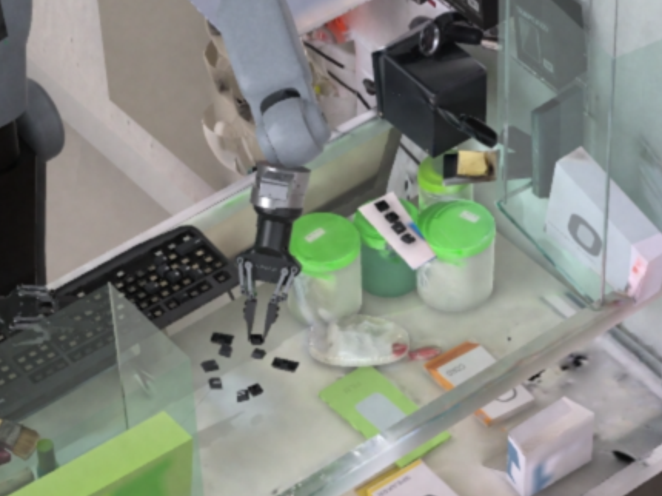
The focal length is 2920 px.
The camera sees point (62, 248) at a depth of 5.74 m.
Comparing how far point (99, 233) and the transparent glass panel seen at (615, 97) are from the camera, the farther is point (99, 233).
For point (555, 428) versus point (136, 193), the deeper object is point (136, 193).
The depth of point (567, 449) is 4.30 m.
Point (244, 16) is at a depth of 4.10 m.
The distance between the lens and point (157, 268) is 4.28 m.
